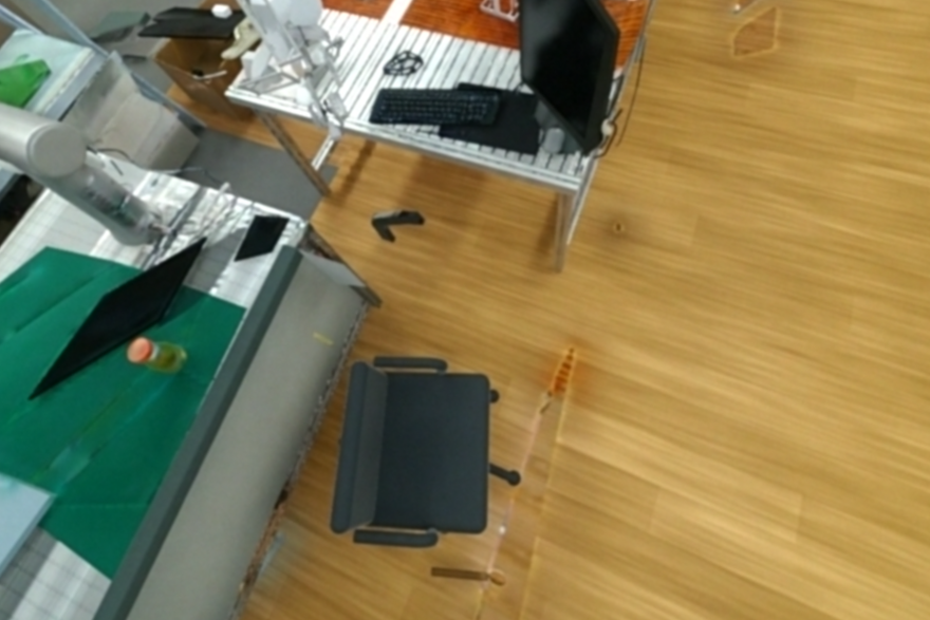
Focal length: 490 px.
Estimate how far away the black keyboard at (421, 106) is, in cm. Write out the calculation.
Real span ~ 38.3 cm
Edges: (373, 106), (497, 107)
Span in the image = sqrt((497 - 373)**2 + (107 - 106)**2) = 124 px
Depth = focal length * real span / span in the image = 490 * 38.3 / 124 = 151.3 cm
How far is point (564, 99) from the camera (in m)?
1.242
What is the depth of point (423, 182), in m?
2.269
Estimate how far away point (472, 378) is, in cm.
143.9
